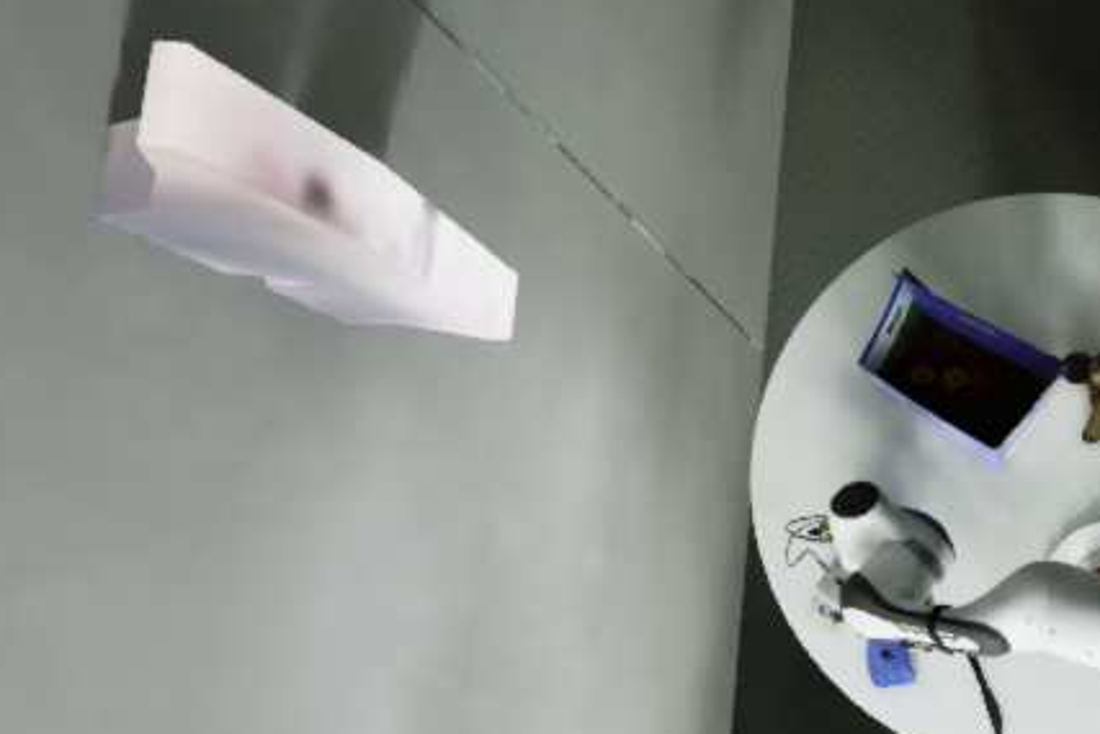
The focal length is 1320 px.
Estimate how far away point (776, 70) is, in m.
3.28
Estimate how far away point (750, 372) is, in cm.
317.6
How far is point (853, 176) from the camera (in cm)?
332.8
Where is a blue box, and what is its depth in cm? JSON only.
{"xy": [957, 364], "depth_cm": 211.2}
